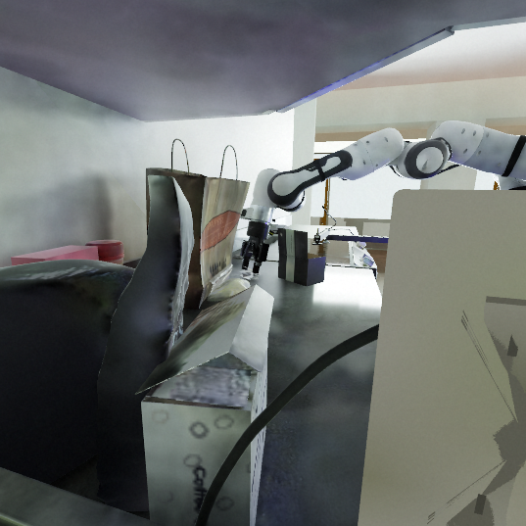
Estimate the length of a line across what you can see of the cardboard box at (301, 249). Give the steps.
Physical size ~ 16.7 cm
Edges: (301, 231), (302, 284)
Apparent size = sqrt((302 - 301)**2 + (284 - 231)**2) = 53 px
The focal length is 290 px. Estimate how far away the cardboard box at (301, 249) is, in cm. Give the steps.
Distance from the camera = focal length * physical size / apparent size = 290 * 16.7 / 53 = 91.4 cm
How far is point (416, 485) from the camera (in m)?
0.078
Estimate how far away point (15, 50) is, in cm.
41.1
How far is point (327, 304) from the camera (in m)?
0.755
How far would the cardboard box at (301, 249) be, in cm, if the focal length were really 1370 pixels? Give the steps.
Distance from the camera = focal length * physical size / apparent size = 1370 * 16.7 / 53 = 431.7 cm
